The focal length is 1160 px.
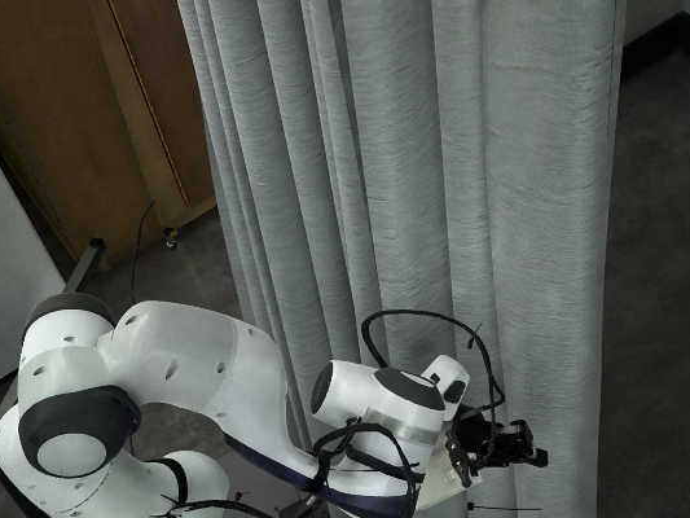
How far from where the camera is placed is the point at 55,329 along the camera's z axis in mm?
1233

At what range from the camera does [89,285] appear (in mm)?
3289

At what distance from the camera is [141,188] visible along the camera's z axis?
308.3 centimetres

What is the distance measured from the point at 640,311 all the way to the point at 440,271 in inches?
62.42

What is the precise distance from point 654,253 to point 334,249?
1546 millimetres

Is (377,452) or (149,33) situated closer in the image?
(377,452)

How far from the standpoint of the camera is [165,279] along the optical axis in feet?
10.718

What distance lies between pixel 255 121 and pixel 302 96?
3.94 inches

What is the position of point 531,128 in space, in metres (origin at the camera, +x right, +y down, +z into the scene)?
(0.197, -0.138, 1.224)

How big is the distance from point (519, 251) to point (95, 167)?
1.770m

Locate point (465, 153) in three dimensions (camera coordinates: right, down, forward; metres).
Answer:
(0.137, -0.120, 1.314)

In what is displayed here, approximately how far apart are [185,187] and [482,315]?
173.8 cm

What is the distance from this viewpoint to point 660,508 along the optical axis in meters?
2.687

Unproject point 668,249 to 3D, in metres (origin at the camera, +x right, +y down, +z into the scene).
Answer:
(0.868, -0.026, 3.096)

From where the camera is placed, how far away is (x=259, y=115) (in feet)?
5.275

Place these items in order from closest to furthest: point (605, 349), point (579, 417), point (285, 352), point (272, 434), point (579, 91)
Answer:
point (579, 91)
point (272, 434)
point (579, 417)
point (285, 352)
point (605, 349)

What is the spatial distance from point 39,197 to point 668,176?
1729 millimetres

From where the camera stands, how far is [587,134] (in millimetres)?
1204

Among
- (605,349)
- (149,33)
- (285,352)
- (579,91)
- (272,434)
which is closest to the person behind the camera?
(579,91)

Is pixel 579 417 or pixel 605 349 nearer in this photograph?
pixel 579 417

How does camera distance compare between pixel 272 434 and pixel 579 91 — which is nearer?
pixel 579 91

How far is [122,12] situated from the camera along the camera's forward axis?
8.778ft

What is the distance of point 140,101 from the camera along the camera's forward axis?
2883mm
